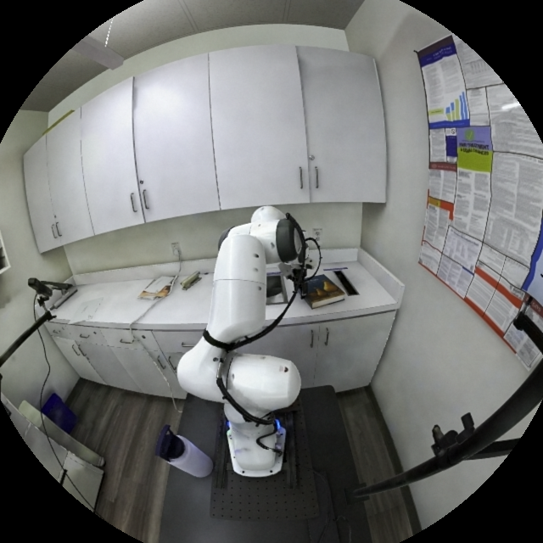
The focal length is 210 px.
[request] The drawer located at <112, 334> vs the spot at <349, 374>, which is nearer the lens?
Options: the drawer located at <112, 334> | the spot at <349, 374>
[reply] the drawer located at <112, 334>
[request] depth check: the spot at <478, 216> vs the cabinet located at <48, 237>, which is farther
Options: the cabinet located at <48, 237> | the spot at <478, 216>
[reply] the cabinet located at <48, 237>
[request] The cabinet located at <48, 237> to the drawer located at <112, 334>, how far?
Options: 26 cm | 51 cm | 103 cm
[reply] 103 cm
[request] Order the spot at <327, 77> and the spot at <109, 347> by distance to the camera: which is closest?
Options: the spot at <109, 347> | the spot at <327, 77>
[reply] the spot at <327, 77>
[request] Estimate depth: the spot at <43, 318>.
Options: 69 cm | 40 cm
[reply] 40 cm
